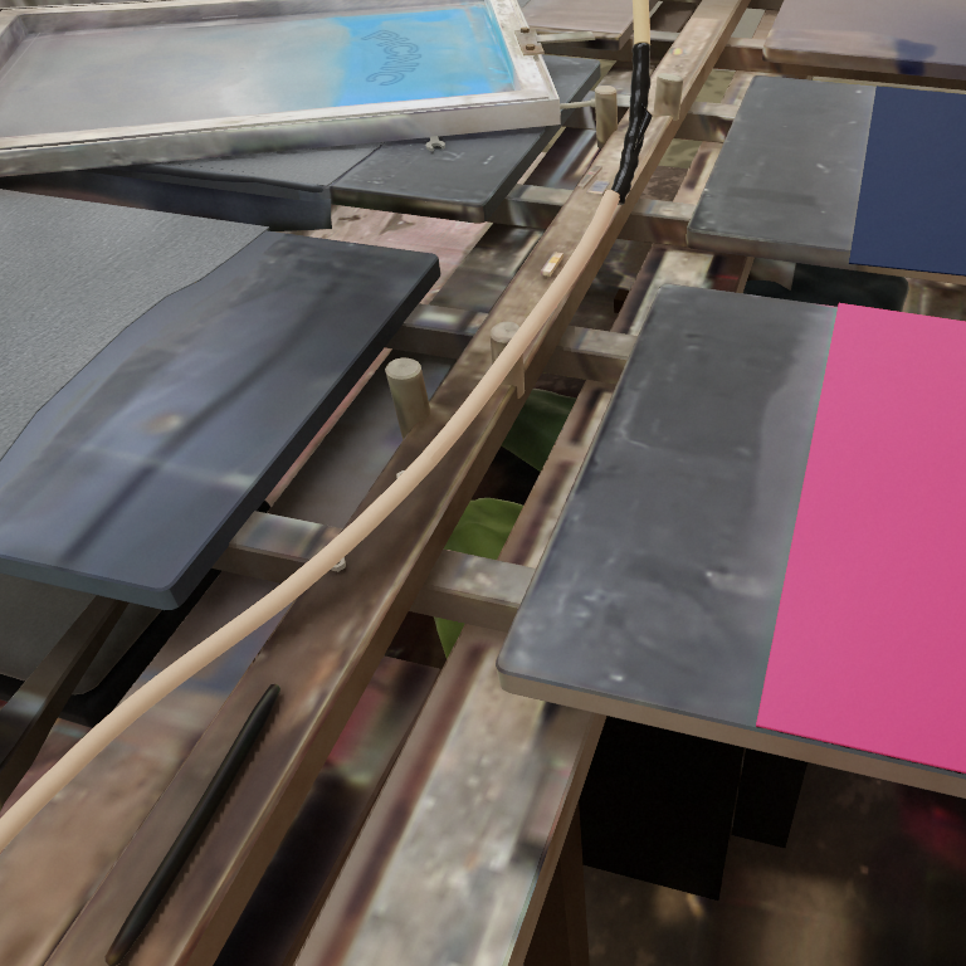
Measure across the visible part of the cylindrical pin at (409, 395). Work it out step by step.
Real size ≈ 4.4 cm
Edge pixels: (400, 358), (416, 422)
Size in the image = sqrt((416 - 400)^2 + (422 - 358)^2) = 66 px
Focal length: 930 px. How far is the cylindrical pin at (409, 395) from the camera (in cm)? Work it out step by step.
Distance = focal length * real size / size in the image = 930 * 4.4 / 66 = 62.0 cm
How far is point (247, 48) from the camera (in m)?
1.192
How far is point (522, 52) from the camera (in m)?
1.100
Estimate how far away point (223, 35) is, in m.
1.228
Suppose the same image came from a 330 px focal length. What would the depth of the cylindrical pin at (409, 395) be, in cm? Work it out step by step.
Distance = focal length * real size / size in the image = 330 * 4.4 / 66 = 22.0 cm
